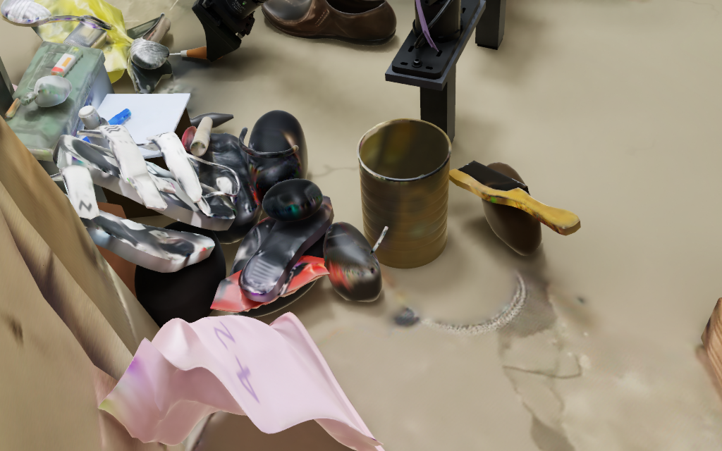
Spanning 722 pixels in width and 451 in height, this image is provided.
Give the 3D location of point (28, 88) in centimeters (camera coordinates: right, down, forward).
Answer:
(-46.5, -19.2, 114.6)

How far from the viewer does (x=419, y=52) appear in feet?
3.637

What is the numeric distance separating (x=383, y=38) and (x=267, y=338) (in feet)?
2.525

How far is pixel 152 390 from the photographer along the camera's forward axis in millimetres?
738

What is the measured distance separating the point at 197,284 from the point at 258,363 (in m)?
0.237

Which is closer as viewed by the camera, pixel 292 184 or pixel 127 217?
pixel 292 184

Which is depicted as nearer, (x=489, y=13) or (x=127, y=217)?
(x=127, y=217)

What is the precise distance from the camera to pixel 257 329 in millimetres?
854

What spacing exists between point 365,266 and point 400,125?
0.197 m

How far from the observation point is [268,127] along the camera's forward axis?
1185 millimetres

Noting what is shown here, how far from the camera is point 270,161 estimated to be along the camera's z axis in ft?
3.726

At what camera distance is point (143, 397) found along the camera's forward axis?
0.754 m

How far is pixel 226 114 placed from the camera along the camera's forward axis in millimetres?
1331

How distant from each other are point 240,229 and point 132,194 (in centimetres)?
17.9

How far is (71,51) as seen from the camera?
3.963 ft

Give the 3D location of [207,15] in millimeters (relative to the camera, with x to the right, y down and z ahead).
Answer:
(-255, -349, 1365)

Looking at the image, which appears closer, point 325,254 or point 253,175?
point 325,254
